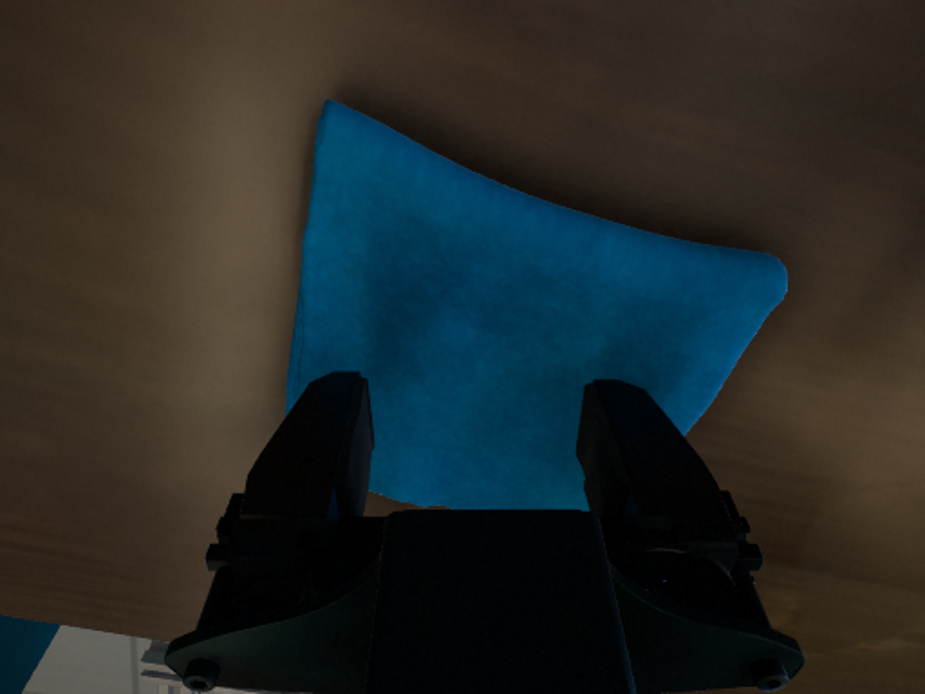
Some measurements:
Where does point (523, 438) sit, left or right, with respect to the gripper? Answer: Right, that's it.
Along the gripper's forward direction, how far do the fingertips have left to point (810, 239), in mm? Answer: Approximately 23 mm.
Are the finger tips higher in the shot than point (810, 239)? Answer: No.
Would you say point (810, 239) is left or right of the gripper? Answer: I'd say right.
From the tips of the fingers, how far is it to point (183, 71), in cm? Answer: Looks like 9.9 cm.
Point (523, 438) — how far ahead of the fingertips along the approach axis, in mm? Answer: 11 mm from the fingertips.
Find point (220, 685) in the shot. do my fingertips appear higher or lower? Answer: The fingertips are higher in the shot.
